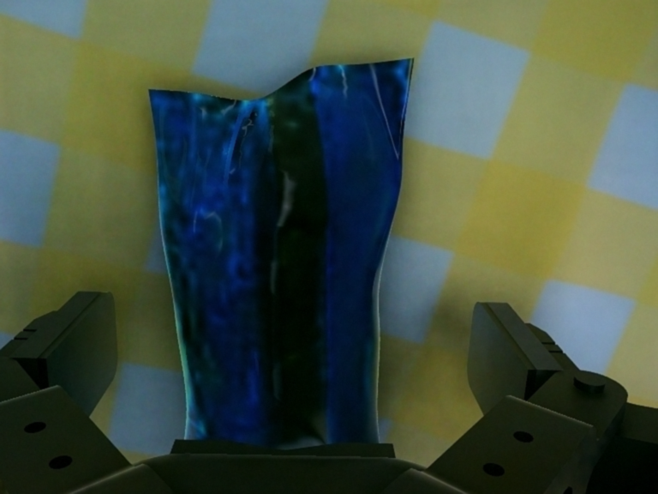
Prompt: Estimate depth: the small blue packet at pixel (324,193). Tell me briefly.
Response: About 12.8cm.

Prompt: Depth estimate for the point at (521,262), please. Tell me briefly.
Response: Depth: 16.8cm.

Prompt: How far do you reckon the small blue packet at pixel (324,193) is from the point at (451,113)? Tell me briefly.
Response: Somewhere around 4.9cm.

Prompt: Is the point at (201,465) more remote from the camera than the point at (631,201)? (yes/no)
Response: no

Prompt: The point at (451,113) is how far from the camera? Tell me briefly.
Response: Estimated at 15.7cm.

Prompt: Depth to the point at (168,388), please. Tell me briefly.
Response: 17.5cm.

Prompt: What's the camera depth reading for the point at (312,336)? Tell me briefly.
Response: The depth is 13.8cm.

